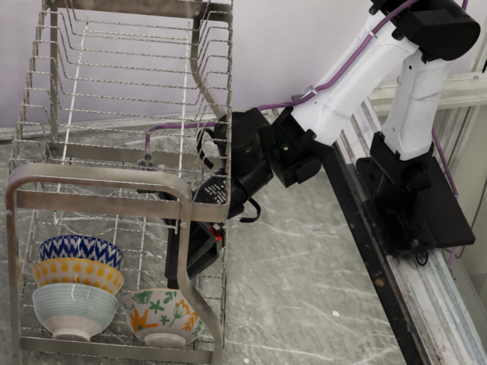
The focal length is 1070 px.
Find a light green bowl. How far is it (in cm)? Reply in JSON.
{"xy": [56, 313], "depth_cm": 137.0}
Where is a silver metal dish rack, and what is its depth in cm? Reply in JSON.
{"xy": [40, 171], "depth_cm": 111.7}
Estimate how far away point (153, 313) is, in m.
1.36
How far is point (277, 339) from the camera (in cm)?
150.9
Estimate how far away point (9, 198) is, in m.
1.14
